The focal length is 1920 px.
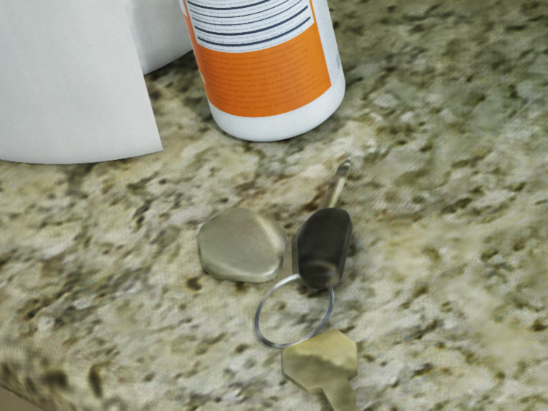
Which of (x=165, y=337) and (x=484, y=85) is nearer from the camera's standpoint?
(x=165, y=337)

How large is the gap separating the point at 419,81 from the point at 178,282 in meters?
0.124

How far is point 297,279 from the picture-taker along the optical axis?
62.4cm

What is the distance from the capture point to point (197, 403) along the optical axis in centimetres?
58.9

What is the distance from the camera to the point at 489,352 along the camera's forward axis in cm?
57.9

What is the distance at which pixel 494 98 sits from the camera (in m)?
0.676

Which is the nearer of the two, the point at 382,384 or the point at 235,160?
the point at 382,384

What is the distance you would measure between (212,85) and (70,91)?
0.050 m

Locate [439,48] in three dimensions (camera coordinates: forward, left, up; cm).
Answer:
(70.7, -6.1, 5.8)

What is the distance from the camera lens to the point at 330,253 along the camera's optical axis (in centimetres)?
61.8

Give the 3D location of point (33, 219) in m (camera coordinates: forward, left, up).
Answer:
(0.678, 0.085, -0.005)

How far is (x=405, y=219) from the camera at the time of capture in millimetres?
636

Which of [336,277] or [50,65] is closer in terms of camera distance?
[336,277]

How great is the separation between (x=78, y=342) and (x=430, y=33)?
187 mm

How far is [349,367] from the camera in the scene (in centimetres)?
58.3

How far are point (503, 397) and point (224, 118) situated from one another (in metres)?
0.171

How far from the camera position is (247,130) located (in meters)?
0.680
